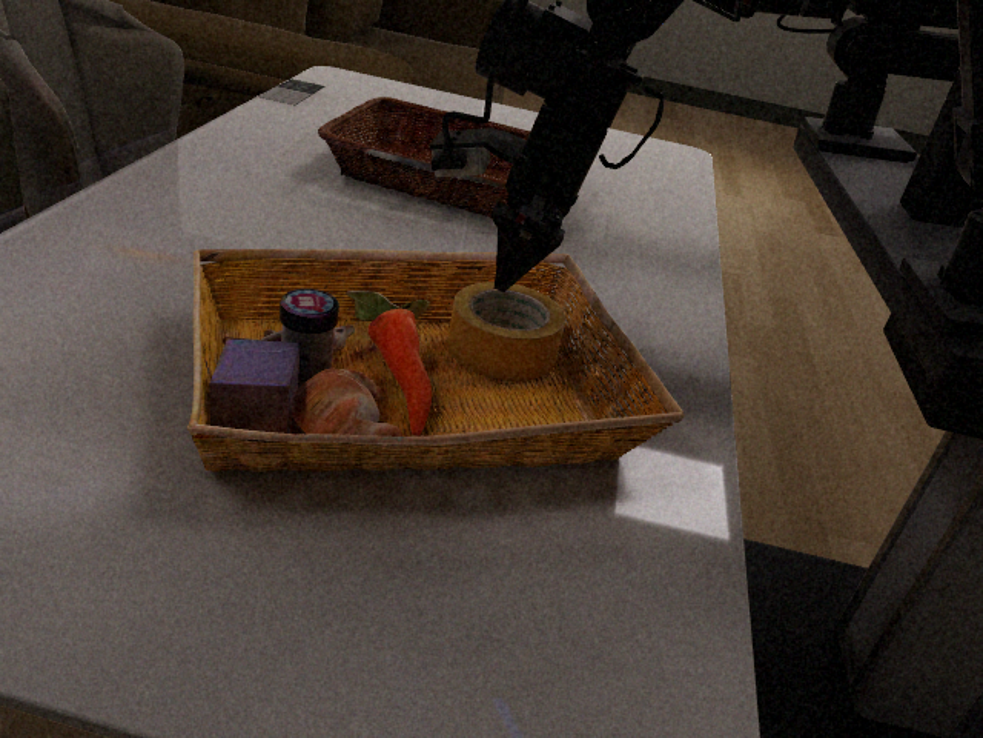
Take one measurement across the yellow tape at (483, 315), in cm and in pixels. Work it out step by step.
Actual size ≈ 10.8 cm
Opposite edges: (450, 322), (560, 341)
Apparent size = √((560 − 450)² + (341 − 322)²) = 112 px
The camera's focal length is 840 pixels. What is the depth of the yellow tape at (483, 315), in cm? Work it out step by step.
Distance = focal length × actual size / apparent size = 840 × 10.8 / 112 = 81.0 cm
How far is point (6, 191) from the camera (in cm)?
105.0
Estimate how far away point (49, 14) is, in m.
1.258
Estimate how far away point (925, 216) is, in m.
0.854
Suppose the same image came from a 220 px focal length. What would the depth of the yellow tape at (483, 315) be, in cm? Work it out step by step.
Distance = focal length × actual size / apparent size = 220 × 10.8 / 112 = 21.2 cm
